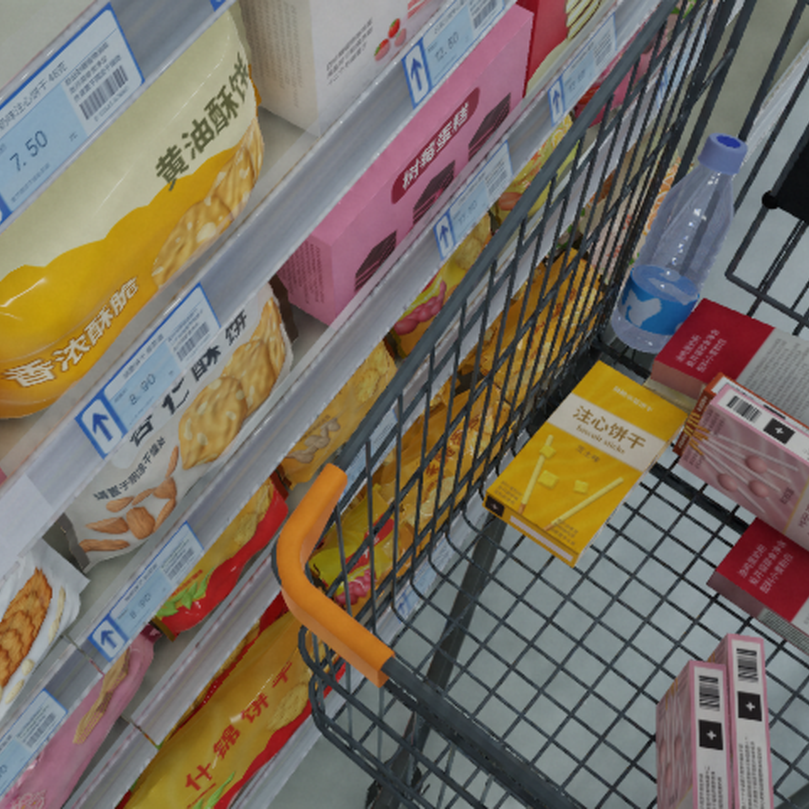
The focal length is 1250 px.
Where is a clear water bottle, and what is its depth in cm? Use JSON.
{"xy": [683, 240], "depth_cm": 93.2}
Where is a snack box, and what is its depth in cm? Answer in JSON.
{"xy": [754, 570], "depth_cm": 87.8}
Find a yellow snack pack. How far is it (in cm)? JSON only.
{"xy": [543, 506], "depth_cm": 90.6}
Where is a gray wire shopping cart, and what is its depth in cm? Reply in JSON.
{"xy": [346, 639], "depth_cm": 58.5}
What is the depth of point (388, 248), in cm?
84.5
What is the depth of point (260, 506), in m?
0.96
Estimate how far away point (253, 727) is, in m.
1.08
